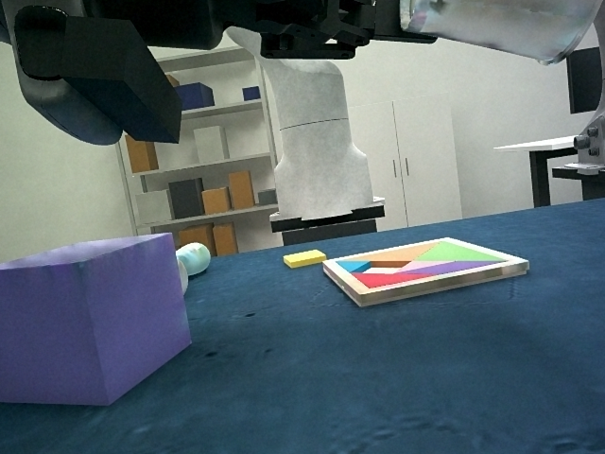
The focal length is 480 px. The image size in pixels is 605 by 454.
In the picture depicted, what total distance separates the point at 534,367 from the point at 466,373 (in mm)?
27

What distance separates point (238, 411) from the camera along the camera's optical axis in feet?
0.652

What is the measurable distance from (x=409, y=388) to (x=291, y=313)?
132 millimetres

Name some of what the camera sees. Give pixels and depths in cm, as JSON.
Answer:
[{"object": "small yellow square tile", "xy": [318, 255], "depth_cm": 46.2}, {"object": "orange triangle tile", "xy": [402, 254], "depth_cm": 39.8}, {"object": "green triangle tile", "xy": [437, 253], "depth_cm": 38.3}, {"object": "tangram puzzle tray", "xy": [407, 288], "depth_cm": 31.1}, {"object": "purple block", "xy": [57, 333], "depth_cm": 22.4}, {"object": "purple parallelogram tile", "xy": [450, 267], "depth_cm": 33.7}]

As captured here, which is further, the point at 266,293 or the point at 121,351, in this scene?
the point at 266,293

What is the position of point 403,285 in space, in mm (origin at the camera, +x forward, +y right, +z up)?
(312, 65, -38)

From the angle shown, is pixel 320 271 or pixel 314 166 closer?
pixel 320 271

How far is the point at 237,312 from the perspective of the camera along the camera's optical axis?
338 mm

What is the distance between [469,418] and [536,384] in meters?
0.035

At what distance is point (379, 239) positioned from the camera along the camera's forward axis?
528 mm

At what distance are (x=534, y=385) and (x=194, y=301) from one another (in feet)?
0.884

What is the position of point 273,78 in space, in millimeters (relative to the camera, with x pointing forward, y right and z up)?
(725, -43, 223)

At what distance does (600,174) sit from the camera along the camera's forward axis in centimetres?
72.3

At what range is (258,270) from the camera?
469 mm

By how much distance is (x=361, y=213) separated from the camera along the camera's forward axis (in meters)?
0.714

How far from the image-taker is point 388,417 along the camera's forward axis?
177 millimetres

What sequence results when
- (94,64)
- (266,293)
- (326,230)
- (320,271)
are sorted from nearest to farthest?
(94,64), (266,293), (320,271), (326,230)

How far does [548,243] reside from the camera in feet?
1.302
